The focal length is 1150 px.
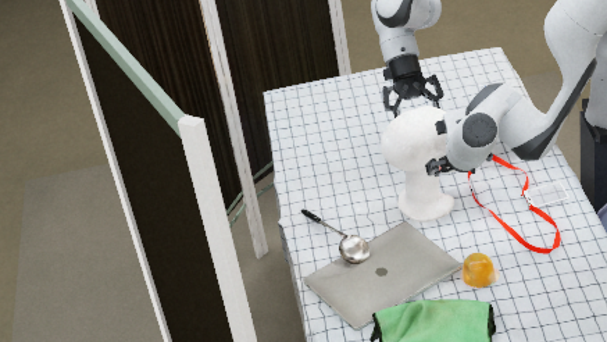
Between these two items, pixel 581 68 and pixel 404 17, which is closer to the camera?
pixel 581 68

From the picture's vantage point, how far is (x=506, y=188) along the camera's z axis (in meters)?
2.835

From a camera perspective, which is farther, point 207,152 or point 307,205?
point 307,205

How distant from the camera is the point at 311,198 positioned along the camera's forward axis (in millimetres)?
2914

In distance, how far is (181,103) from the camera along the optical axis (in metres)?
3.286

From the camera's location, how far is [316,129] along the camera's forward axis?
3.151m

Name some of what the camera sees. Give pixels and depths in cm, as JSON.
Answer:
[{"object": "silver ladle", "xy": [353, 250], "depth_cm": 269.5}, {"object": "green cloth", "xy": [459, 335], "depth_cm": 245.0}, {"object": "red lanyard", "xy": [524, 243], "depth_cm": 265.6}, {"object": "grey laptop", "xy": [378, 282], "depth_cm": 261.5}, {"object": "orange dome", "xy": [471, 271], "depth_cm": 256.1}, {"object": "card holder", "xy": [549, 193], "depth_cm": 278.0}]

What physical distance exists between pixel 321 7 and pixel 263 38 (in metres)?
0.261

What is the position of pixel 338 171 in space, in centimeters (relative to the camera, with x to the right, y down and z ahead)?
(9.0, 0.2, 298.8)

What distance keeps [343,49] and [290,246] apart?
1201mm

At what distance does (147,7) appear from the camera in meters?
3.054

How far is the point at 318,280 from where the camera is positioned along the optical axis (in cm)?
265.2

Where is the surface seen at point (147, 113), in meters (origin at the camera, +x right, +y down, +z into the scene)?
(-0.214, -0.079, 1.587)

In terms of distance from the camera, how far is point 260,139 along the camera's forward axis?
145.53 inches

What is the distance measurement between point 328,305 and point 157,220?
0.821 metres

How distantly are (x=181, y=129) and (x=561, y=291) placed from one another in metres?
1.346

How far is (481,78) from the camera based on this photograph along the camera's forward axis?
3.234 meters

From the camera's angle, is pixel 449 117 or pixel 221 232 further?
pixel 449 117
